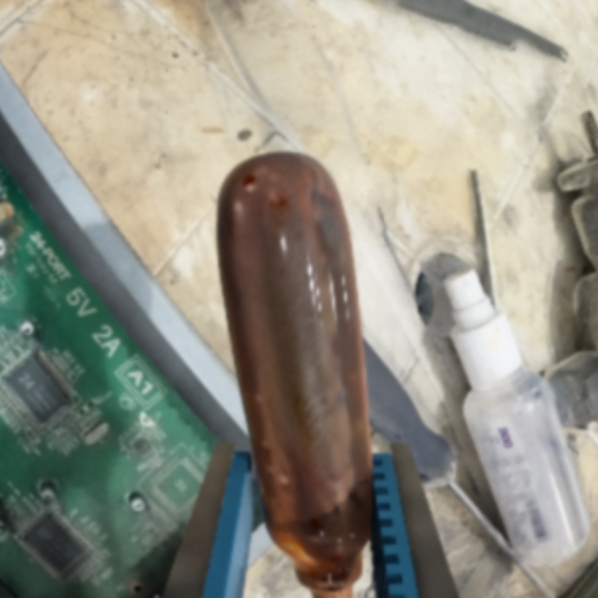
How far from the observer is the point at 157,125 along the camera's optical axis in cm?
21.3

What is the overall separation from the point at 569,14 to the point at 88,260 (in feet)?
1.16

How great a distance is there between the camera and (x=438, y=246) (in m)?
0.27

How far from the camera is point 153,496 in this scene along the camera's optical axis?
19.5 cm

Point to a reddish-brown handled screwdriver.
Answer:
(315, 492)

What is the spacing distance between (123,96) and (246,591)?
0.21 metres

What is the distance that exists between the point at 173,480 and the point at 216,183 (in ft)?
0.39

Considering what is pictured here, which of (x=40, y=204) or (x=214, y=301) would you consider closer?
(x=40, y=204)

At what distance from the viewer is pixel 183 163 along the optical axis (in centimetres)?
21.7

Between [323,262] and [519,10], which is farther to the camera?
[519,10]

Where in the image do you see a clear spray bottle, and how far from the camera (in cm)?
(545, 482), 23.3 cm

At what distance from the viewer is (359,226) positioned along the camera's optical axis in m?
0.25

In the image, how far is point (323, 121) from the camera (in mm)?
244

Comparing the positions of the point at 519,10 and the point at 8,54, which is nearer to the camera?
the point at 8,54

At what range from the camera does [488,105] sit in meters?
0.29

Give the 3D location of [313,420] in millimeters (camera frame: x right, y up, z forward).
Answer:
(2, -20, 91)

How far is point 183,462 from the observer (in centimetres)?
20.1

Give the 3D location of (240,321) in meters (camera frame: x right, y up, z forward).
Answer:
(-0.010, -0.004, 0.093)

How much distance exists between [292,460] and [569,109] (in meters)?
0.32
